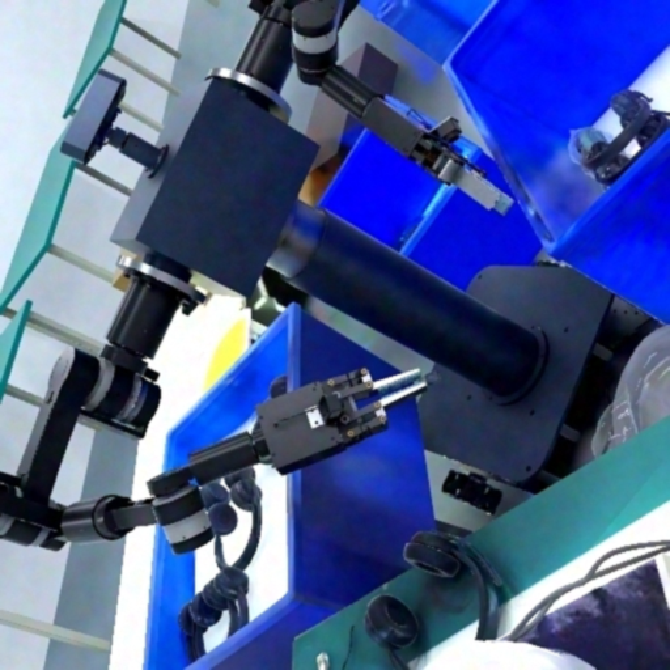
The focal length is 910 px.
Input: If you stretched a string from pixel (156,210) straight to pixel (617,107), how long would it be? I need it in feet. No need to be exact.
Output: 3 ft
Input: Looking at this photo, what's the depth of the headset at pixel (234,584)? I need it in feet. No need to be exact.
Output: 6 ft
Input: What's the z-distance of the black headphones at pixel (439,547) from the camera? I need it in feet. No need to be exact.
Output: 4 ft
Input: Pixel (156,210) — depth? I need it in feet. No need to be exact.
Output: 5 ft
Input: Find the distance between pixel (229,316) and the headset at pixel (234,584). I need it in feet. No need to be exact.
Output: 4 ft
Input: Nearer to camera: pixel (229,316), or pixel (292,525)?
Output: pixel (292,525)
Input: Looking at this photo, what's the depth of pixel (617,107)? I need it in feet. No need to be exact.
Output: 6 ft
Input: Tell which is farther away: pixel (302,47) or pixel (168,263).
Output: pixel (168,263)
